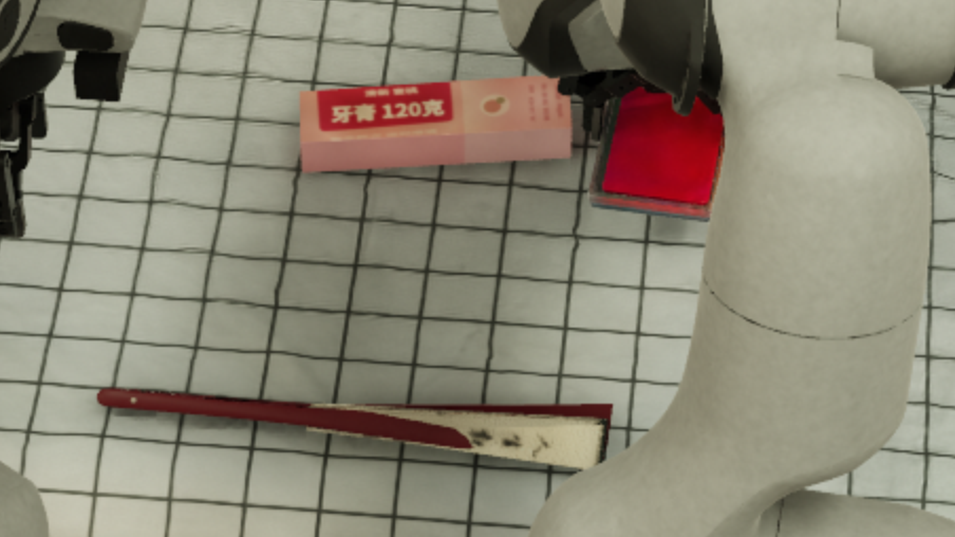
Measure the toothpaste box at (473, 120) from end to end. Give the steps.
Physical size ≈ 18.2 cm
Opposite edges: (300, 131), (570, 115)
Size in the image = sqrt((570 - 300)^2 + (131 - 115)^2) = 270 px
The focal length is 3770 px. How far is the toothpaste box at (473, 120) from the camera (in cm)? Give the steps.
Distance = focal length * physical size / size in the image = 3770 * 18.2 / 270 = 254.1 cm
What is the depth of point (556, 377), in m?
2.458
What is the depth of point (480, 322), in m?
2.483
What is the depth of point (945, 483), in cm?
242.0
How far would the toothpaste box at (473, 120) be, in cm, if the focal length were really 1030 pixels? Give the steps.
Distance = focal length * physical size / size in the image = 1030 * 18.2 / 270 = 69.4 cm
